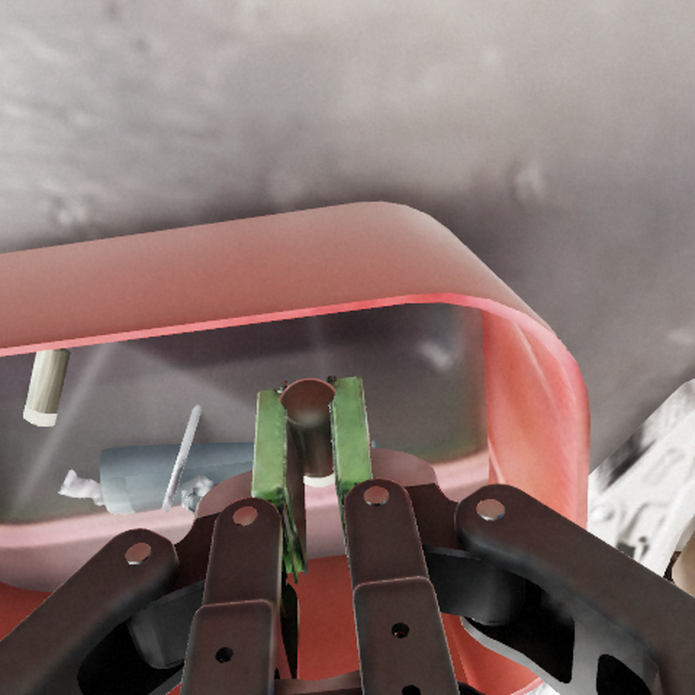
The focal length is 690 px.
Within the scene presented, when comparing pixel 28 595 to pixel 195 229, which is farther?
pixel 28 595

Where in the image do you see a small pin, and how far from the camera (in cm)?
[44, 373], 18.4 cm

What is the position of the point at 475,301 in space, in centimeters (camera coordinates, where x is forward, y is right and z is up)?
(12.5, 2.3, 0.8)

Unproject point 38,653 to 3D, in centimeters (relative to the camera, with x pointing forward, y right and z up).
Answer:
(10.2, -4.6, -4.5)

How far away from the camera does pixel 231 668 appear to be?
93 millimetres

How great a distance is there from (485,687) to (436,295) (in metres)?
0.118

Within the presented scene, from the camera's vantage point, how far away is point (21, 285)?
0.514ft

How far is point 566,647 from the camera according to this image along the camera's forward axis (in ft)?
0.393

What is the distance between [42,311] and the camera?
0.139 metres

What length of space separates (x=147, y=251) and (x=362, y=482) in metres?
0.082

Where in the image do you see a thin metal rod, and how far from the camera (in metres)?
(166, 504), 0.192 metres

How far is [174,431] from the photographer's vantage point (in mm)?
198

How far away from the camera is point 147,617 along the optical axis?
11.6 centimetres

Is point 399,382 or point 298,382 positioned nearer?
point 298,382

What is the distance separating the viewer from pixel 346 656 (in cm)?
20.0

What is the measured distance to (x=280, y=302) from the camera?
0.127 m

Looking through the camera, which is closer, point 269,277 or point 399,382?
point 269,277

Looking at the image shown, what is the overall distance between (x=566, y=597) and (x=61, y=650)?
75 millimetres
